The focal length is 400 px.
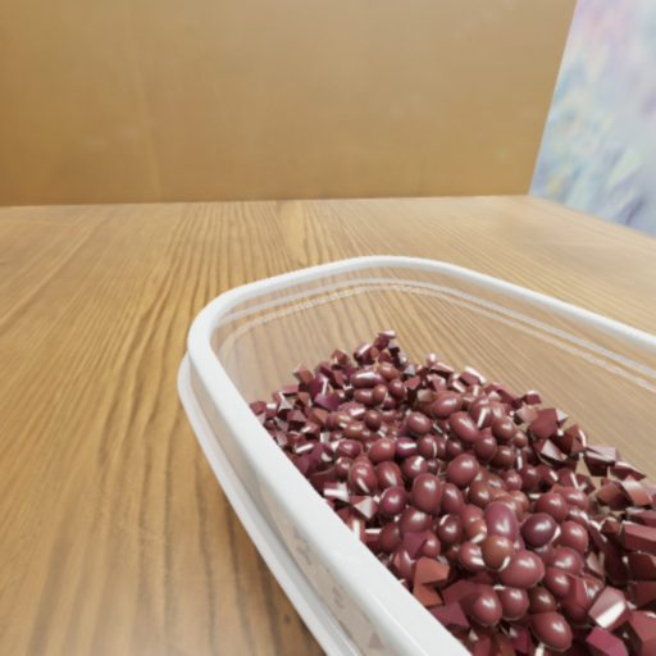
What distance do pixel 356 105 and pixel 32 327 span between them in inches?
18.71

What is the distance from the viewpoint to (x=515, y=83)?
1.891ft

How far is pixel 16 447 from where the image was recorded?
0.171 metres

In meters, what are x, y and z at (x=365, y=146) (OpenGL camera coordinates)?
(0.054, 0.259, -0.571)

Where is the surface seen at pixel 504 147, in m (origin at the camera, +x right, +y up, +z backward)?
(0.272, 0.278, -0.618)

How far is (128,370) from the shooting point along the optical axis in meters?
0.219

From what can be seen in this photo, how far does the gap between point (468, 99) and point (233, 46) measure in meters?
0.327

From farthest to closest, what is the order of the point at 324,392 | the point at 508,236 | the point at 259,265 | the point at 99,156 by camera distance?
the point at 99,156, the point at 508,236, the point at 259,265, the point at 324,392

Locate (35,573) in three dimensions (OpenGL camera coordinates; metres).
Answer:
(-0.093, -0.078, -0.127)

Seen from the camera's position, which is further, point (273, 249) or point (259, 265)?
point (273, 249)

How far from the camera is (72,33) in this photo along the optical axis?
0.446 metres

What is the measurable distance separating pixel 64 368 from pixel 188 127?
1.331 ft

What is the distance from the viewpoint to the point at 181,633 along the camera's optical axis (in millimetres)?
114

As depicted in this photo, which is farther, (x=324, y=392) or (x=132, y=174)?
(x=132, y=174)

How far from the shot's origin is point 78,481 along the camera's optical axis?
0.515 ft

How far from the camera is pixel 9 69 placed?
1.471 ft

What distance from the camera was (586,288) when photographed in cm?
33.5

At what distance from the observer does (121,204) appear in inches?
21.13

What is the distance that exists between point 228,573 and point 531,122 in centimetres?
70.7

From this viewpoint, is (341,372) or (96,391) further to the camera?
(96,391)

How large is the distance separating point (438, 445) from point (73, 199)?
58.1 centimetres

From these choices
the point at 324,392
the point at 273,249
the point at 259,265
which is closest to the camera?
the point at 324,392

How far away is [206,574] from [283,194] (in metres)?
0.526
